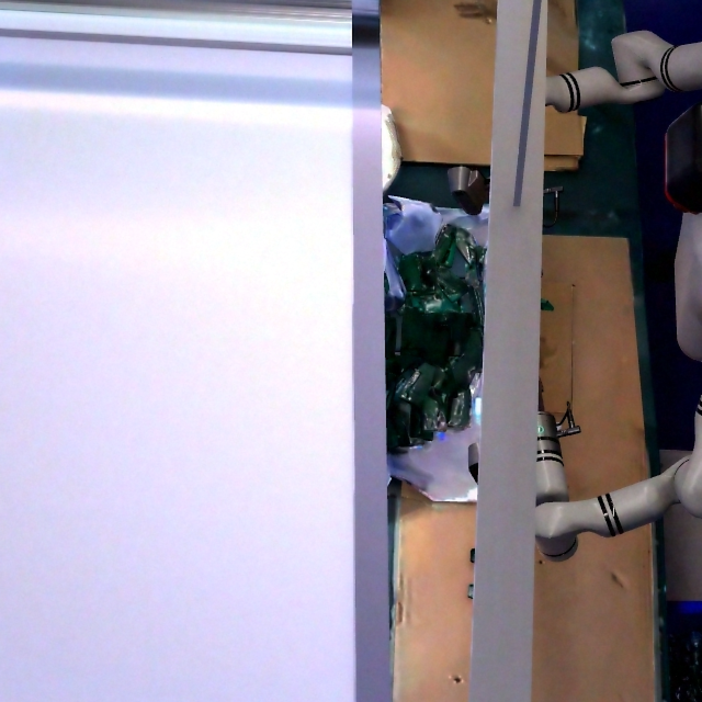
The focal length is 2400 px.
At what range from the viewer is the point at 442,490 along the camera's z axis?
358.8cm

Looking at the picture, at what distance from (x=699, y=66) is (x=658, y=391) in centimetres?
124.9

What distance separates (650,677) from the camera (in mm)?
3411

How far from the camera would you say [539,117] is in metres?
2.08

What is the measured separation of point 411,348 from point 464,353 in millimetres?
82

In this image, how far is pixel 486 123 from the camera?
4.03 meters

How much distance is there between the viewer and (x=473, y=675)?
1.75m

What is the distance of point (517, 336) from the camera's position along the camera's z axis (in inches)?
76.16

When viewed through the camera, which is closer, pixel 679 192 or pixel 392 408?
pixel 679 192

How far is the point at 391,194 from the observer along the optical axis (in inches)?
155.41

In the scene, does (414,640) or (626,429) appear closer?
(414,640)

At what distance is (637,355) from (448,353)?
0.30 meters

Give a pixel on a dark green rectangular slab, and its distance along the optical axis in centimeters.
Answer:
[410, 336], 372.1 centimeters

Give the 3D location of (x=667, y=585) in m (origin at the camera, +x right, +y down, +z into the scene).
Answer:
(0.538, 0.398, 4.074)

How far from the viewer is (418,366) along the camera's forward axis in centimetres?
372.0

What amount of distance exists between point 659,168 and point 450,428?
60.34 inches

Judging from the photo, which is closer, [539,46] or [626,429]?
[539,46]

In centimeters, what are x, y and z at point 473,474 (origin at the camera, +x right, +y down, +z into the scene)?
(17.2, 17.3, 336.9)
